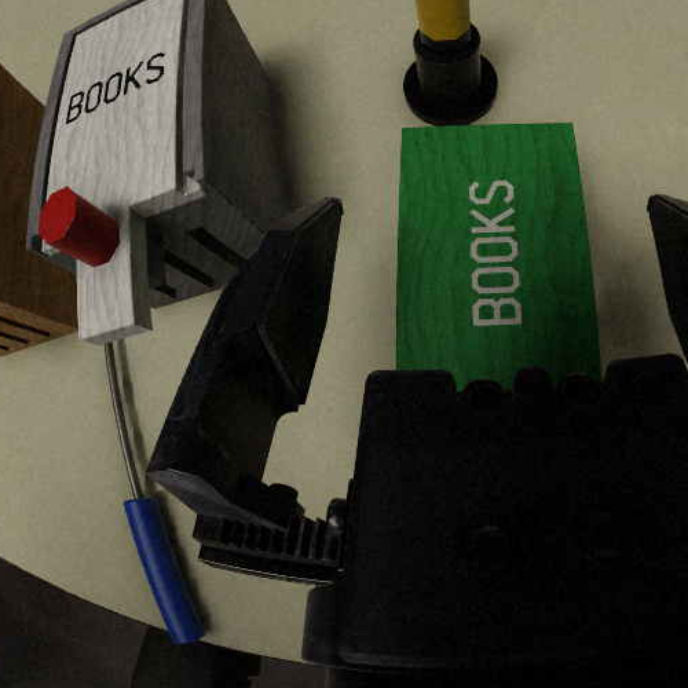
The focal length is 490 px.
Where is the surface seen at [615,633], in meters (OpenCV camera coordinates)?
(0.019, 0.026, 0.032)

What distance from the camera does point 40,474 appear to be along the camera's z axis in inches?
9.04

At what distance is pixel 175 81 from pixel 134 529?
17.4cm

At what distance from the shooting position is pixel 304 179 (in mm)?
210

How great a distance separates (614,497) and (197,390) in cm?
6.1

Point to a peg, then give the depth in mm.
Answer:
[76, 223], 114 mm

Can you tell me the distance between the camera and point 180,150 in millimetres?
135

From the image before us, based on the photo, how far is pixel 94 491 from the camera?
0.717ft

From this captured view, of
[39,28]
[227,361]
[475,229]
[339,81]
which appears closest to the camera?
[227,361]

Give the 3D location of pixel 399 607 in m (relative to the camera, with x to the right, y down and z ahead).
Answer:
(0.003, 0.023, 0.038)

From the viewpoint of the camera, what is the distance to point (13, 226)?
0.192 metres

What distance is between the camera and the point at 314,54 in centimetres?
22.1

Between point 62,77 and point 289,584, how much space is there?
21.6cm

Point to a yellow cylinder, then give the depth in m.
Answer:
[439, 25], 0.146 m

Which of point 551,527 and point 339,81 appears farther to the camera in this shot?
point 339,81

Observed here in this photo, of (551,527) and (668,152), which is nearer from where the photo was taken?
(551,527)

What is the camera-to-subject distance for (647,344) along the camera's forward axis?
16.3cm

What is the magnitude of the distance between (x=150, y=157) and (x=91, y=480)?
0.540 ft

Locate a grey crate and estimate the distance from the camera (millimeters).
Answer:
(255,193), 168 millimeters

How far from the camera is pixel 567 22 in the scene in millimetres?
187
